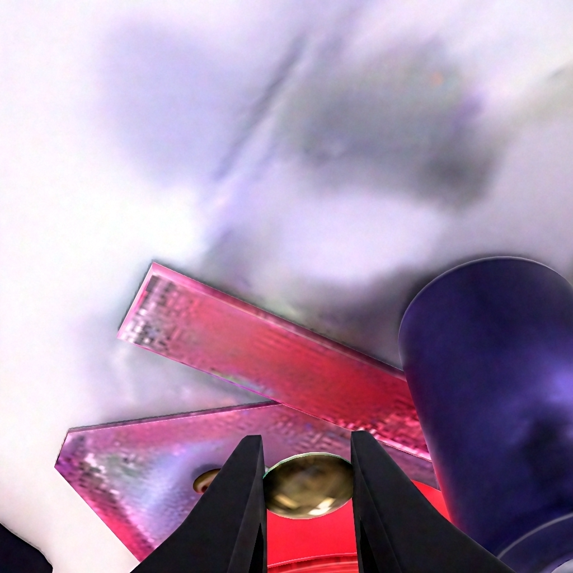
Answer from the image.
**How much distance separates the camera from the point at x=525, y=341 (centimetres)?**
16.5cm

**Using depth, how far is the red strip near x=382, y=403 from the metal button near x=323, y=490 (centimetres)?**
12.1cm

**What's the camera depth reading for the metal button near x=323, y=490 (centimetres)?**
11.0cm

**Checking: how far is the red strip near x=382, y=403 from my camera right now (centimetres)?**
22.7cm

**How far from the camera would you say the point at x=461, y=411 is (centimetres)?**
16.2cm

**Compute the depth of the point at x=161, y=294 in camera coordinates. (in centimetres)**
20.1cm

